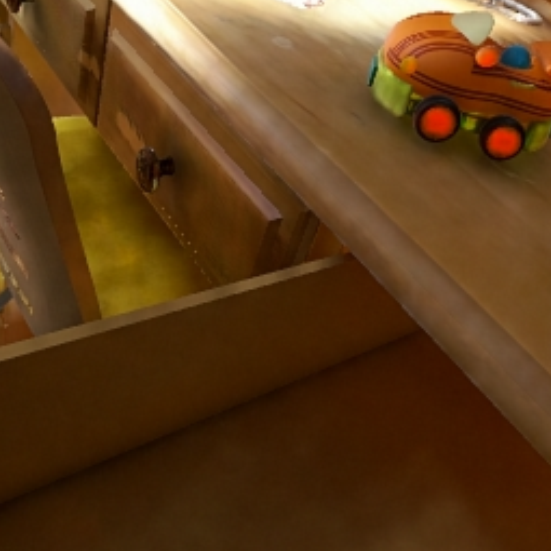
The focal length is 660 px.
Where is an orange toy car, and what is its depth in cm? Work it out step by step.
Location: (467, 93)
Edges: (450, 137), (492, 13)
Apparent span = √((492 - 450)² + (137 - 13)²) = 131 px
Actual span ≈ 8.0 cm
Distance from the camera = focal length · actual span / apparent span = 660 · 8.0 / 131 = 40.3 cm
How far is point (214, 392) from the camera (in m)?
0.38
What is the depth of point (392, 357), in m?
0.49
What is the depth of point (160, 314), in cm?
30.4
